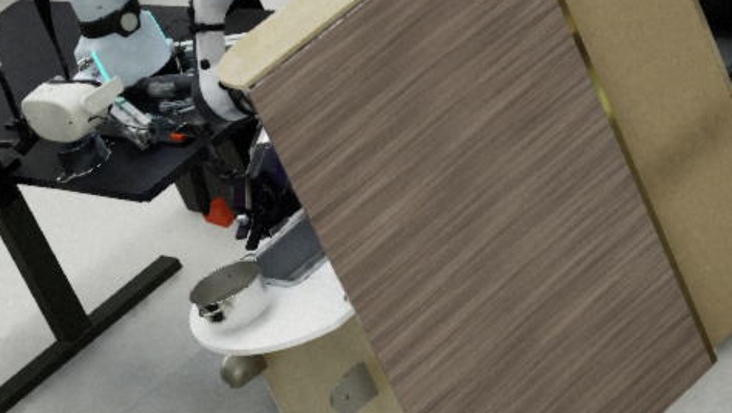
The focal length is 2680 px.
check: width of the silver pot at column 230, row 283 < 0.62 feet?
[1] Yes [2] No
[1] Yes
